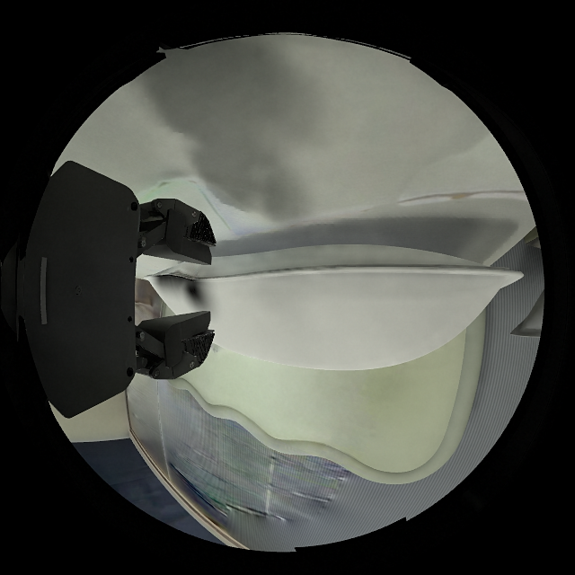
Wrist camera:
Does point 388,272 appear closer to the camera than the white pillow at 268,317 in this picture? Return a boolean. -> true
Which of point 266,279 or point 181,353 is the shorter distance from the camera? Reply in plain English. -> Between point 181,353 and point 266,279, the nearer to the camera turns out to be point 181,353.
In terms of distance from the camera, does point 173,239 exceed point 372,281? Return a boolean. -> false
